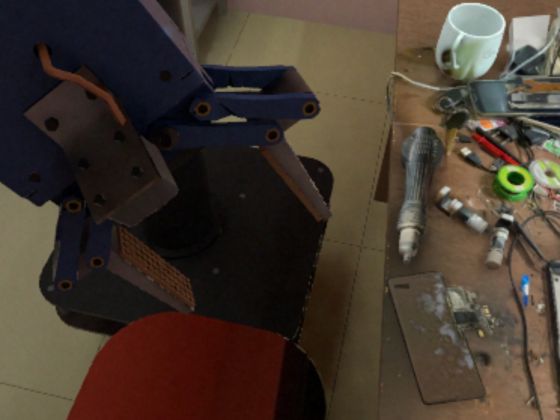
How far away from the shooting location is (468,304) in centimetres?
66.0

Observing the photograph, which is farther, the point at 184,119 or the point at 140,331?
the point at 140,331

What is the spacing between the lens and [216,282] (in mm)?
1099

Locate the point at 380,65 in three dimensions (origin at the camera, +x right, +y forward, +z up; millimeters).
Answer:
(367, 2060, 526)

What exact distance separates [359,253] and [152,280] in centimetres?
134.6

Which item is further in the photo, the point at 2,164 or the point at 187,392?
the point at 187,392

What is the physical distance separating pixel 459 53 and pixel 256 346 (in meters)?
0.553

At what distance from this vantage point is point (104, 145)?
0.194m

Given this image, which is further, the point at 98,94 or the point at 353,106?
the point at 353,106

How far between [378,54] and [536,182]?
4.695ft

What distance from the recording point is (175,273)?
0.290 m

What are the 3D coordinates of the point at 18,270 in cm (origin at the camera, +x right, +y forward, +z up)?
(-71.9, 154.6, -16.7)

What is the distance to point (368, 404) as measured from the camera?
1321 millimetres

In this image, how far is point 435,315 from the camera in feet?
2.140

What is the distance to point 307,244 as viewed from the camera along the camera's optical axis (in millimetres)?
1152

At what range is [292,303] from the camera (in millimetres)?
1072

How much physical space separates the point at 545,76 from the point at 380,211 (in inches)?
33.18

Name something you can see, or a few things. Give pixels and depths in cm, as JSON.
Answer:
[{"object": "mug", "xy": [471, 30], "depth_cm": 91.7}, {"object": "small circuit board", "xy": [476, 316], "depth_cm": 65.0}, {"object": "open phone", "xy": [557, 89], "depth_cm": 83.2}]
